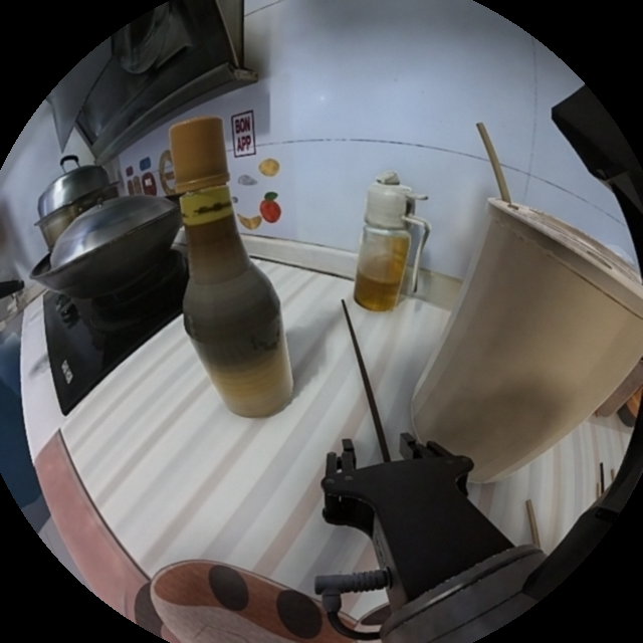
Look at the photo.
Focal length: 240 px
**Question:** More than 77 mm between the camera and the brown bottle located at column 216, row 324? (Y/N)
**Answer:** Y.

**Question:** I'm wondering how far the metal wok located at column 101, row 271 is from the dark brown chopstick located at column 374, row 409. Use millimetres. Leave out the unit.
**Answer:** 381

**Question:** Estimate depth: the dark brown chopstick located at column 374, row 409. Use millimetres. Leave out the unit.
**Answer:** 223

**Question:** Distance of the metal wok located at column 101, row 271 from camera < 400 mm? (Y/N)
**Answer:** Y.

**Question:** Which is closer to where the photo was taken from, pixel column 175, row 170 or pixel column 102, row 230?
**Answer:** pixel column 175, row 170

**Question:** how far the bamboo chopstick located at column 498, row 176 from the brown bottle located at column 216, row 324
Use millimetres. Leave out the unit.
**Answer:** 221

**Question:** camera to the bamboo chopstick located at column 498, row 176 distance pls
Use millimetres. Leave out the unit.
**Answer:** 120

